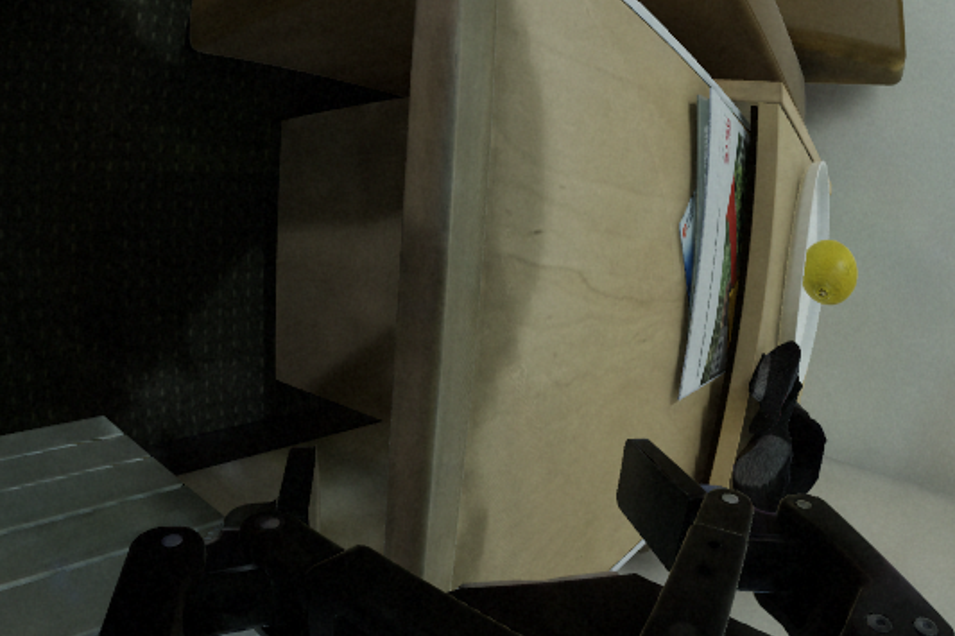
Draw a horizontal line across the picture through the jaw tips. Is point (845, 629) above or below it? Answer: below
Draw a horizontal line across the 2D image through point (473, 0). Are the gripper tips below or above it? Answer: below
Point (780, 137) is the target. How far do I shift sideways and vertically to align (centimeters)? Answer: 29.9cm right, 14.5cm up
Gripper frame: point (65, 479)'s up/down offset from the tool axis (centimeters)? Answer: 14.3cm down
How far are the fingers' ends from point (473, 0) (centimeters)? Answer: 14.0cm
